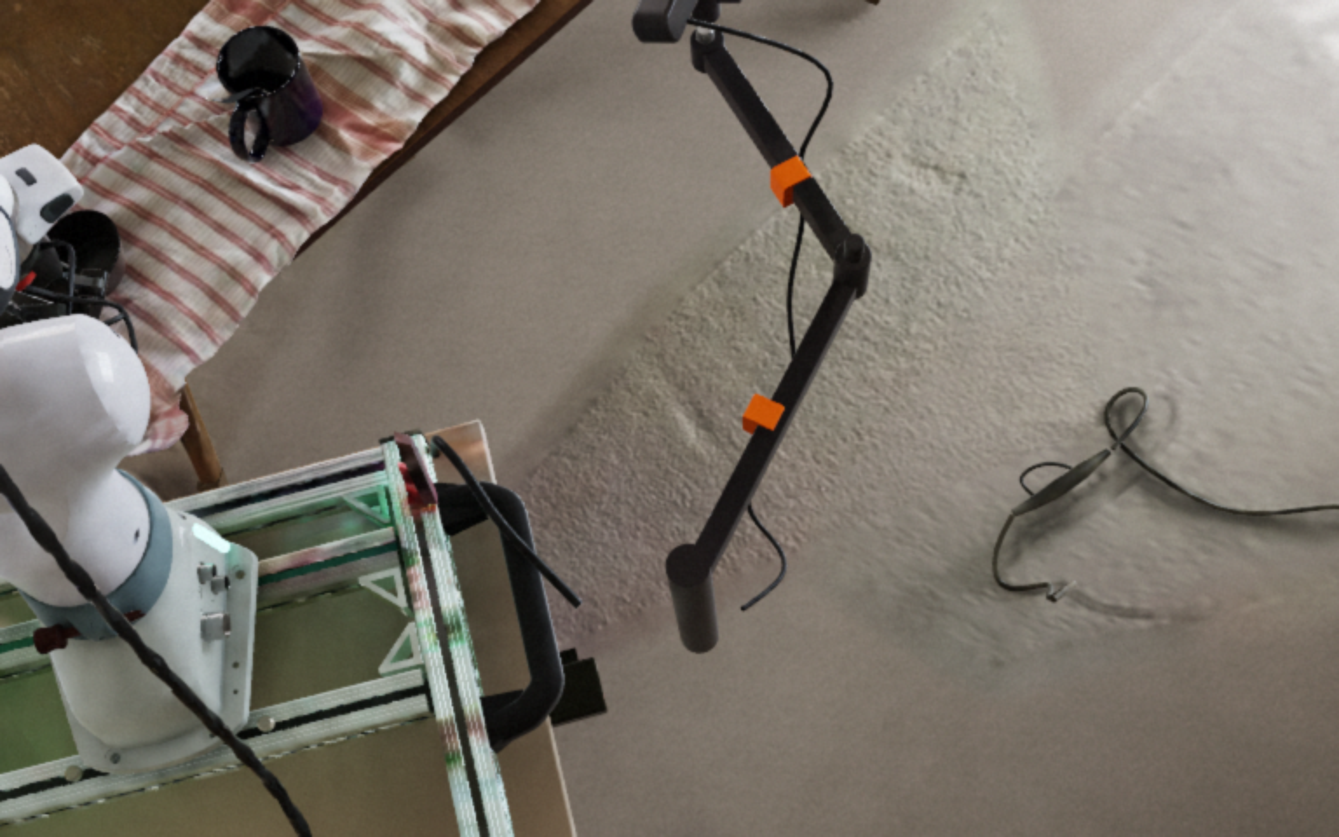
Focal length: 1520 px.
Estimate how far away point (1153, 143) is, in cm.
242.2
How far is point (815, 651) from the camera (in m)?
2.146
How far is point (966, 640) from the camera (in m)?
2.138
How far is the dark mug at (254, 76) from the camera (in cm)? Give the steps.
Physical span: about 12.1 cm
Endpoints: (235, 34), (286, 146)
Span in pixels = sqrt((286 - 235)^2 + (146 - 34)^2) = 123 px
Depth = focal length * physical span / span in pixels = 1520 * 12.1 / 123 = 149.5 cm
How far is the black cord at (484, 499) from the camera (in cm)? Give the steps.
Physical span: about 19.5 cm
Endpoints: (430, 440), (580, 603)
Span in pixels = sqrt((580 - 430)^2 + (603 - 440)^2) = 222 px
Depth = focal length * physical span / span in pixels = 1520 * 19.5 / 222 = 133.5 cm
